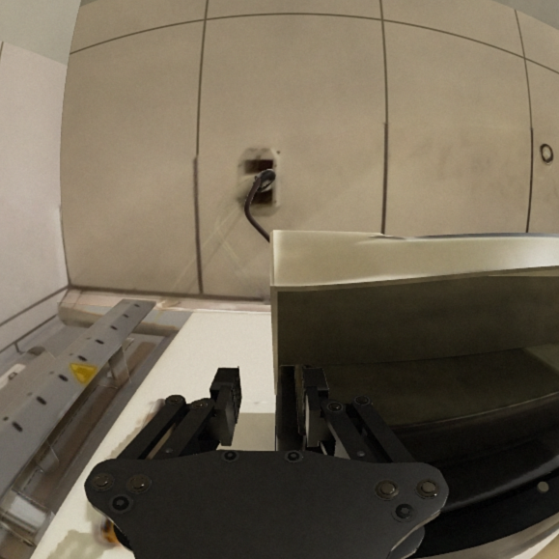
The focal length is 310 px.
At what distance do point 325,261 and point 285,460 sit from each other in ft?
0.228

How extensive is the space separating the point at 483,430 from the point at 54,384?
36.2 centimetres

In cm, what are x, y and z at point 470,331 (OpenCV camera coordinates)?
(18.1, 5.1, 25.2)

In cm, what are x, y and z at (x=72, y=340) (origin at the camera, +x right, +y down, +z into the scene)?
(-37.3, 11.2, 46.4)

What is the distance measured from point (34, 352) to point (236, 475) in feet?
1.545

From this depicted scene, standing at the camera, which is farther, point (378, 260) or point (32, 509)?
point (32, 509)

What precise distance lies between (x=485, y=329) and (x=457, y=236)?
199 mm

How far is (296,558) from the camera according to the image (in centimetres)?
4.2

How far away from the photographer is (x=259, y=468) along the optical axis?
0.067 meters

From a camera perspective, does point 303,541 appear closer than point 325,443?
Yes

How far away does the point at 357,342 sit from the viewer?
0.824ft

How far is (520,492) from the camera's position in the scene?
118 millimetres

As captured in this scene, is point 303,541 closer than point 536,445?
Yes

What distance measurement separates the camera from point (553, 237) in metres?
0.108

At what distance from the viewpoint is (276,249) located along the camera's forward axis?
11.9 cm

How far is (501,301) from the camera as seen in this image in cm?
24.5

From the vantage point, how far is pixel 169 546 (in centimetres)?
4.3

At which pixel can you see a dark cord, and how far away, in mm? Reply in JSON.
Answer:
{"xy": [265, 178], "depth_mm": 448}
